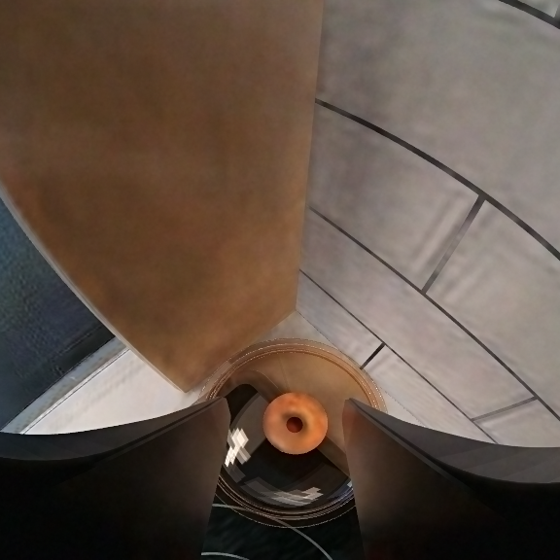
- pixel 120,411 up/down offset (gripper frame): Down by 33 mm
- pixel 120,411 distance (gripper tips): 91 mm
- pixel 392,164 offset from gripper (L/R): Right by 26 mm
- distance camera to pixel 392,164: 65 mm
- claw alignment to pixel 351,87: Right by 16 mm, up by 93 mm
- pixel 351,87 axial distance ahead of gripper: 12 mm
